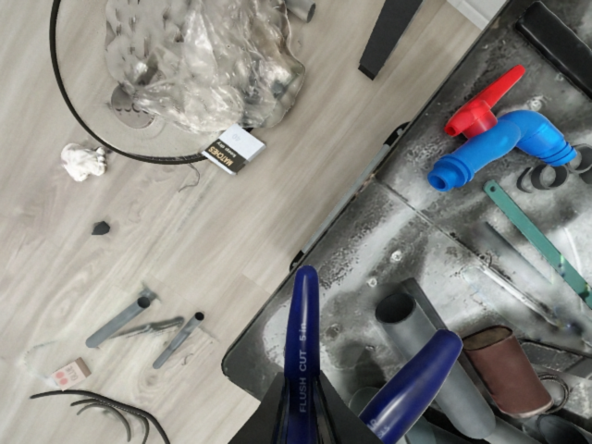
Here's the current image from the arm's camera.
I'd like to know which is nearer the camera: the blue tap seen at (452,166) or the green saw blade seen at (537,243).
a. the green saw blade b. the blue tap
b.
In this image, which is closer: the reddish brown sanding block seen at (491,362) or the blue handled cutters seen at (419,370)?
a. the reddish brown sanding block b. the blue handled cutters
b.
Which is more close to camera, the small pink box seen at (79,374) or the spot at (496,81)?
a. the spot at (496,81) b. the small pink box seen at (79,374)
a.
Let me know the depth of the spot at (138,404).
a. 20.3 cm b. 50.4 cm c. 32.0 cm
b.
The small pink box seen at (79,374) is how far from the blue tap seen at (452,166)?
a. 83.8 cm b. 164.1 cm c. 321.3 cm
a.
